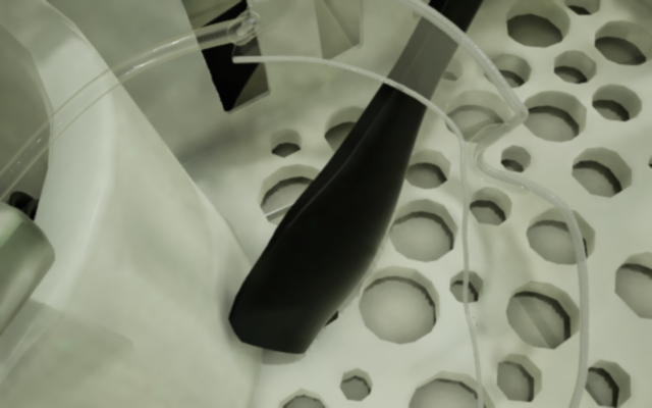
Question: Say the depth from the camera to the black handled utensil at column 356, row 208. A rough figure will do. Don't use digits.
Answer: sixteen centimetres

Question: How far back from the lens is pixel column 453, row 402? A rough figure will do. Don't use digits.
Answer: nineteen centimetres

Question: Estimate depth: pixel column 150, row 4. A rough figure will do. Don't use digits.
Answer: seventeen centimetres

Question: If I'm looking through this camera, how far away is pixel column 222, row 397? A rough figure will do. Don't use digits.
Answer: sixteen centimetres

